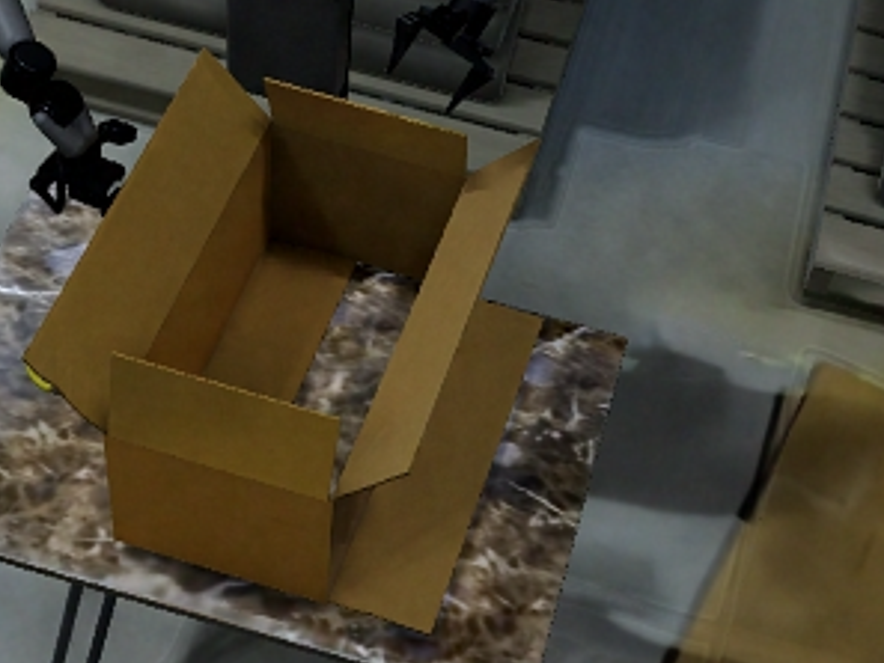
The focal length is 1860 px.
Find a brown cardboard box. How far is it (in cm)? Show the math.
Pixel: (203, 218)
Edge pixels: (211, 570), (354, 104)
Apparent span = √((354 - 211)² + (570 - 104)²) = 487 px
True span ≈ 63.4 cm
Distance from the camera = focal length × true span / apparent span = 1860 × 63.4 / 487 = 242.1 cm
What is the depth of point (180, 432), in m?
2.191
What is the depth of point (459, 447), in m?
2.567
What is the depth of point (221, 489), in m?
2.245
